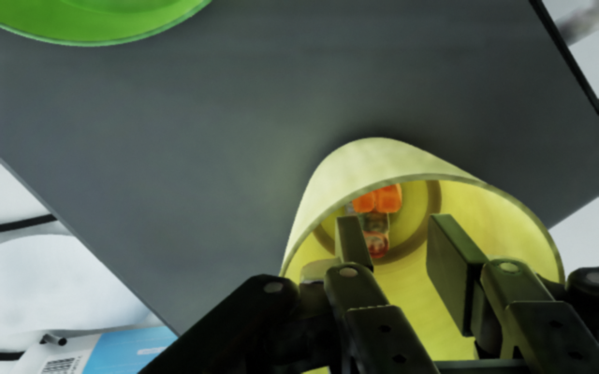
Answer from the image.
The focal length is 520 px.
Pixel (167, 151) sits 97 mm from the gripper's fingertips.
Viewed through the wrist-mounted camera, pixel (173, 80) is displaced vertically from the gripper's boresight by 47 mm up.
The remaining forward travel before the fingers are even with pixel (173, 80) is 48 mm.
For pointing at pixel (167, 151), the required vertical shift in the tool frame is up.
